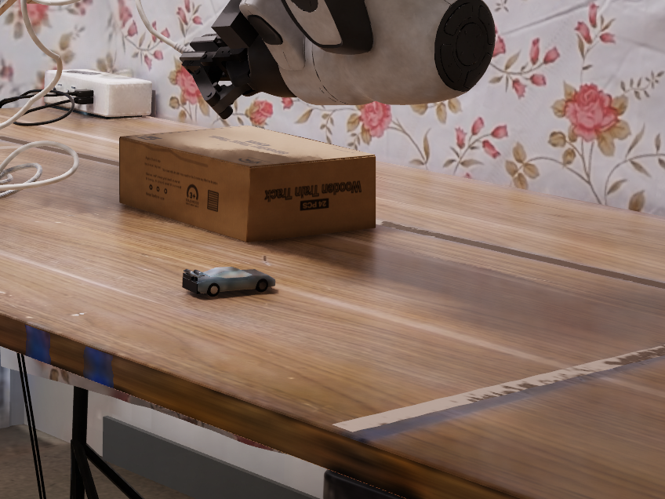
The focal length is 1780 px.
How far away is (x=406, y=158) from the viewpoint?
197.8 centimetres

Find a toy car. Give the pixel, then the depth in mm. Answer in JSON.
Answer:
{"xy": [201, 279], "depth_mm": 1318}

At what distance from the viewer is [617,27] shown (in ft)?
5.811

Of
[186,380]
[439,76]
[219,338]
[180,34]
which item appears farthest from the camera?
[180,34]

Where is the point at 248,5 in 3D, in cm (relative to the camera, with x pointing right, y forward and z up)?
(-6.4, 136.9, 18.7)

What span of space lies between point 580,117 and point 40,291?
0.701 m

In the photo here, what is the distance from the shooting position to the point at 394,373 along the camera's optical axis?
1139 mm

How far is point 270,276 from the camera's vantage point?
1345 millimetres

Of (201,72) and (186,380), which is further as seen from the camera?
(201,72)

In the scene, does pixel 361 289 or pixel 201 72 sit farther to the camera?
pixel 201 72

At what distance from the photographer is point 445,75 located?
129.4cm

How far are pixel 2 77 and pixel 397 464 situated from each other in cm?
160.1

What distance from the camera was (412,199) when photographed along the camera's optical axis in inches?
69.46

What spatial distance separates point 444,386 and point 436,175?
822mm

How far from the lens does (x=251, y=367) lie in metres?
1.138

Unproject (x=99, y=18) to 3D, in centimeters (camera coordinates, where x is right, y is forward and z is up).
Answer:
(-30.7, 234.8, 30.4)

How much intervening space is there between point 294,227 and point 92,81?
2.519ft

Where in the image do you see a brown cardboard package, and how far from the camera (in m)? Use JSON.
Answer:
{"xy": [285, 198], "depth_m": 1.537}

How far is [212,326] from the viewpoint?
1.236 m
